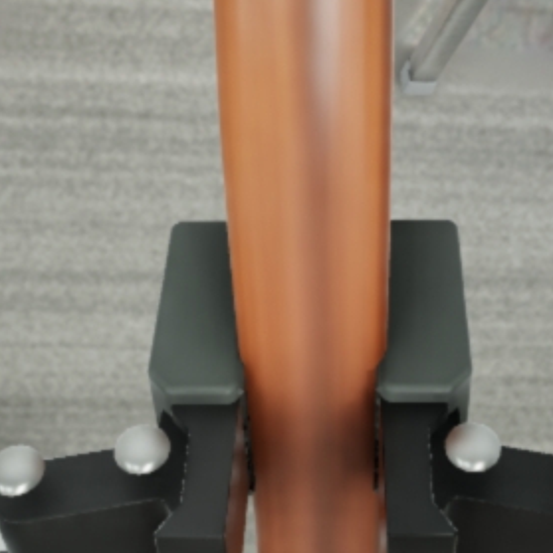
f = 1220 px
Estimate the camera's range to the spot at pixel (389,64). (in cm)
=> 8.7 centimetres or so.
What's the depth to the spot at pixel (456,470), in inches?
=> That's 4.1 inches.
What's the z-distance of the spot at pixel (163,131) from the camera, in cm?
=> Close to 121.9 centimetres.
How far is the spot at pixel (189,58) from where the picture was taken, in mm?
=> It's about 1202 millimetres away.
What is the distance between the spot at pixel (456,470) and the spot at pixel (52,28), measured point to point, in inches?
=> Looks like 45.1 inches.
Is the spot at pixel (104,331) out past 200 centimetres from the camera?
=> No.
